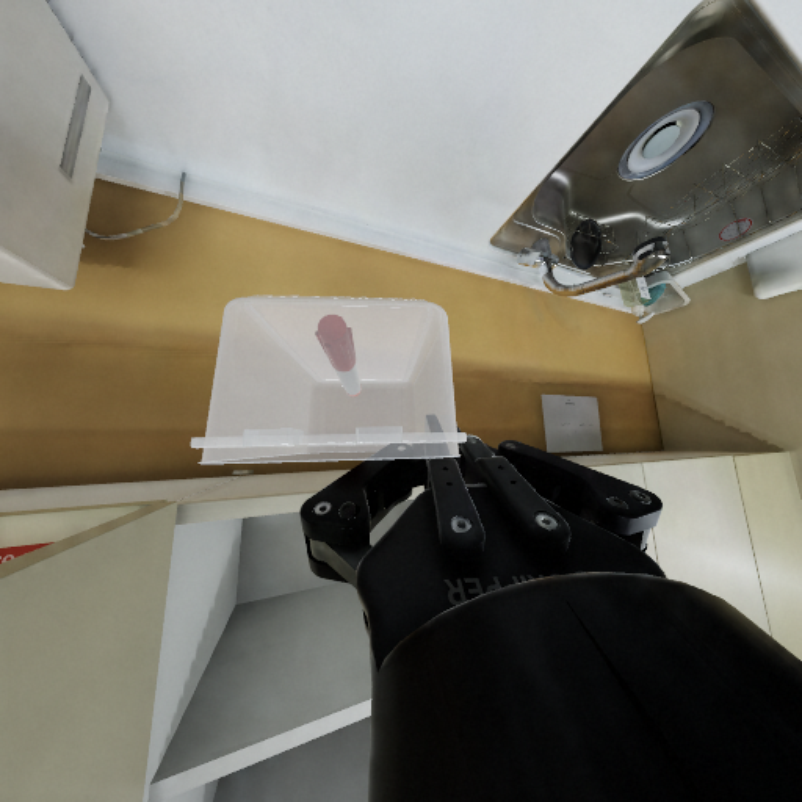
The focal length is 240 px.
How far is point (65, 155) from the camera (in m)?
0.355
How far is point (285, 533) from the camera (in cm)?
53.5
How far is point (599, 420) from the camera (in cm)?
95.6
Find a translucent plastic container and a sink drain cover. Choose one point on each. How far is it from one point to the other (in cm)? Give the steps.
Translucent plastic container: at (382, 398), depth ≈ 10.1 cm
Sink drain cover: at (671, 130), depth ≈ 66.8 cm
Offset across the image ≈ 107.6 cm
Depth offset = 66.8 − 10.1 = 56.7 cm
Total distance = √(offset across the image² + depth offset²) = √(107.6² + 56.7²) = 121.6 cm
